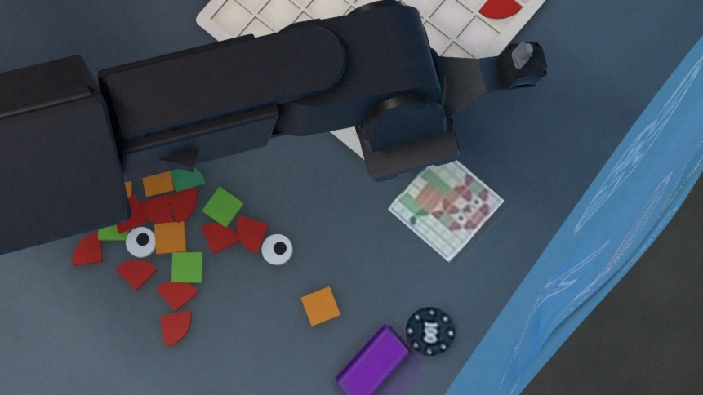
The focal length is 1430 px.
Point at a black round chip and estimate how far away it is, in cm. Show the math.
Pixel: (433, 321)
Edge pixels: (430, 306), (430, 355)
Apparent span = 355 − 306 = 49 px
True span ≈ 3.9 cm
Depth = focal length × true span ÷ apparent span = 1430 × 3.9 ÷ 49 = 113.8 cm
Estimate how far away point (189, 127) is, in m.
0.870
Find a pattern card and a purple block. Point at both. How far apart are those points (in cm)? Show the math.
Pattern card: at (460, 201), depth ≈ 115.1 cm
Purple block: at (363, 366), depth ≈ 112.9 cm
Gap in the image plane ≈ 15.3 cm
Depth gap = 115.1 − 112.9 = 2.2 cm
Straight-line distance = √(gap in the image plane² + depth gap²) = √(15.3² + 2.2²) = 15.5 cm
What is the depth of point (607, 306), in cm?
185.4
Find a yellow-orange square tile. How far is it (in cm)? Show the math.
Pixel: (324, 310)
Edge pixels: (315, 292), (326, 321)
Apparent span = √((326 − 315)² + (321 − 292)²) = 31 px
True span ≈ 2.6 cm
Depth = focal length × true span ÷ apparent span = 1430 × 2.6 ÷ 31 = 119.9 cm
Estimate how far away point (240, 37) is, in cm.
88.9
